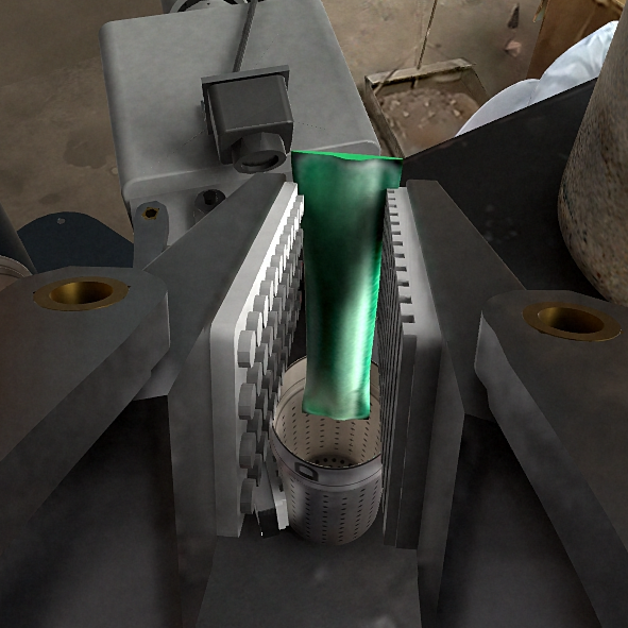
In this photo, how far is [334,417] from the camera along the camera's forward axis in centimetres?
16.1

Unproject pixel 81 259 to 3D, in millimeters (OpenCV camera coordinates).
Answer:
(-333, -78, 956)

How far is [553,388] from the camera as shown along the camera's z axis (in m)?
0.034

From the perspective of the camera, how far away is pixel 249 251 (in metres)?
0.070

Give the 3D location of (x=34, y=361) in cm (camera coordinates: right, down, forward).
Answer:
(-1.5, 0.3, 3.5)

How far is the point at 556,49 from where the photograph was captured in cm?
130.9

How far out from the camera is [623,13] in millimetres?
215

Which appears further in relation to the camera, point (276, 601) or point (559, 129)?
point (559, 129)

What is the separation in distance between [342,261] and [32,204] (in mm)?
1407

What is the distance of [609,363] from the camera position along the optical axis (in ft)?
0.122

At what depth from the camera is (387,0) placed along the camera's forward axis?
184.2 cm

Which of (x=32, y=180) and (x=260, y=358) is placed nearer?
(x=260, y=358)

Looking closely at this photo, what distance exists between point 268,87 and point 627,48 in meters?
0.111

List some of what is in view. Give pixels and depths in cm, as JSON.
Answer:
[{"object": "green plastic tube", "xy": [340, 370], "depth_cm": 13.7}]

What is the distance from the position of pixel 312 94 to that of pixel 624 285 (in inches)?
5.20

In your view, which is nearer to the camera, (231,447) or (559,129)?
(231,447)

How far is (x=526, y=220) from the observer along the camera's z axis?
27.4 cm

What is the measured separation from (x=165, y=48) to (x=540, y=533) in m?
0.263
